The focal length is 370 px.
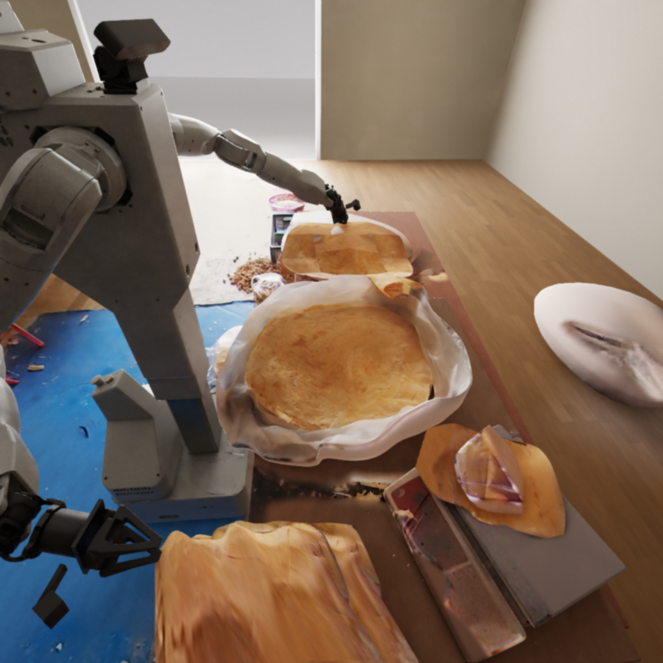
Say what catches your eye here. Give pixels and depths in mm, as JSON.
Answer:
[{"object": "small wrapped food", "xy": [480, 470], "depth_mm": 778}, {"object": "flatbread sheet", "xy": [353, 243], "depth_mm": 1612}, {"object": "long narrow box", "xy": [493, 628], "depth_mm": 643}]

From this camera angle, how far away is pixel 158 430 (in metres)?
1.39

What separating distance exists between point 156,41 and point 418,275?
1.24 m

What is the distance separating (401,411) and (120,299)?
781mm

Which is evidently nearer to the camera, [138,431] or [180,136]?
[180,136]

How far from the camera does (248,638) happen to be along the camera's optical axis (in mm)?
561

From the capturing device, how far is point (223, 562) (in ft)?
2.00

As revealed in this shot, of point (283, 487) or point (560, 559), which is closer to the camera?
point (560, 559)

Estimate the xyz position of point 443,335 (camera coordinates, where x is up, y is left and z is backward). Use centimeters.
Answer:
(-1.3, -34.0, -112.9)

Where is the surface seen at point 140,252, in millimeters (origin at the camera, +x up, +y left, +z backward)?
(189, 455, -882)

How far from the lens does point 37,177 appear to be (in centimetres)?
59.8

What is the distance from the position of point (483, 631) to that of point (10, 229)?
1.09 meters

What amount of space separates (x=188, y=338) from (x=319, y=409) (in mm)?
466

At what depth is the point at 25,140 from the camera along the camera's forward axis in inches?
27.93

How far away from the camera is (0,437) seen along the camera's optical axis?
1.924ft

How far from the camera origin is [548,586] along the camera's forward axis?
665 millimetres

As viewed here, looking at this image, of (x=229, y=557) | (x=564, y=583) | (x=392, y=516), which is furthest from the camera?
(x=392, y=516)

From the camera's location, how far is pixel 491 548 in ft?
2.33
